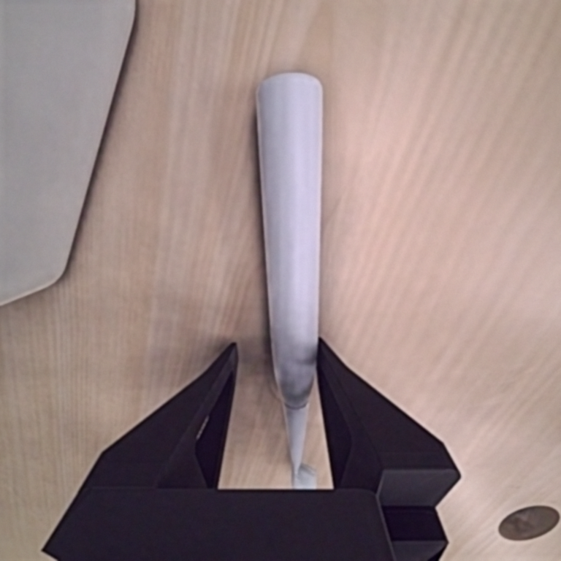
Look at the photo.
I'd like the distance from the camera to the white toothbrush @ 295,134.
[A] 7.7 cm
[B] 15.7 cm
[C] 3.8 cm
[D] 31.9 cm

A

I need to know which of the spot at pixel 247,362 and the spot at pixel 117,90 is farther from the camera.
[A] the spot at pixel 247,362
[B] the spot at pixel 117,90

A

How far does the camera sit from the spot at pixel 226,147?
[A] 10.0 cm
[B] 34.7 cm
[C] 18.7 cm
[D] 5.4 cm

A

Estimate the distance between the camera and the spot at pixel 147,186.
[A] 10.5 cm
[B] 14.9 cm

A

